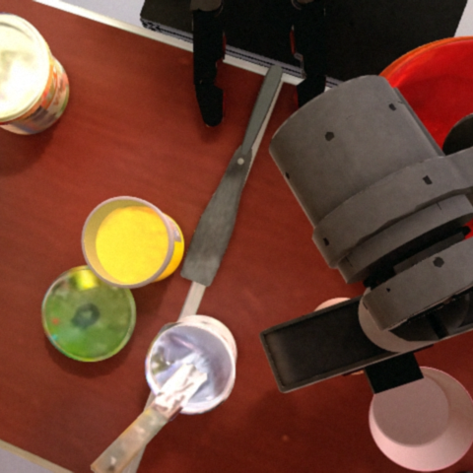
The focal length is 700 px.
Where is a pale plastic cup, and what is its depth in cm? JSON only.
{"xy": [438, 410], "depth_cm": 85.6}
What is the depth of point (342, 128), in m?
0.32
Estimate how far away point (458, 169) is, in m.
0.32
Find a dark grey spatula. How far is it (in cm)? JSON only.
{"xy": [204, 262], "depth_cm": 91.4}
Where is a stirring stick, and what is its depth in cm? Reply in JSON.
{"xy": [161, 409], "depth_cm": 74.7}
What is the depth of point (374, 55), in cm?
116.4
